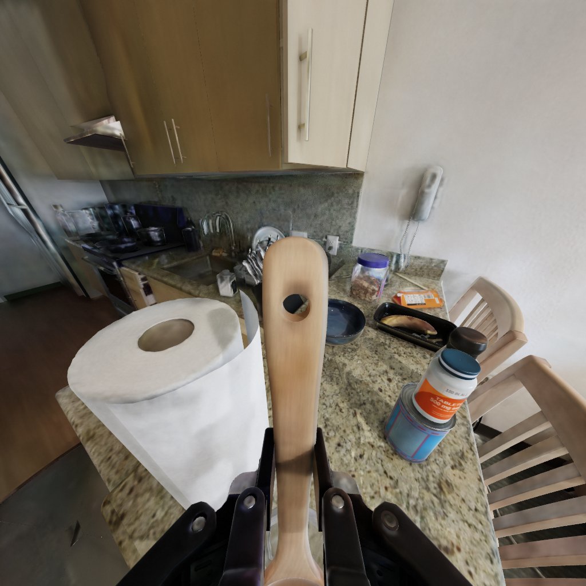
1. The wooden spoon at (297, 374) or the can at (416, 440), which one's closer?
wooden spoon
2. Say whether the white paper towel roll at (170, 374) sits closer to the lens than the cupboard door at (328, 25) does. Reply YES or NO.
YES
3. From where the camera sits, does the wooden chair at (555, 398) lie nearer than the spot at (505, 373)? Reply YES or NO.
YES
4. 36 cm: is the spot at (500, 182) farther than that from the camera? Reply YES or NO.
YES
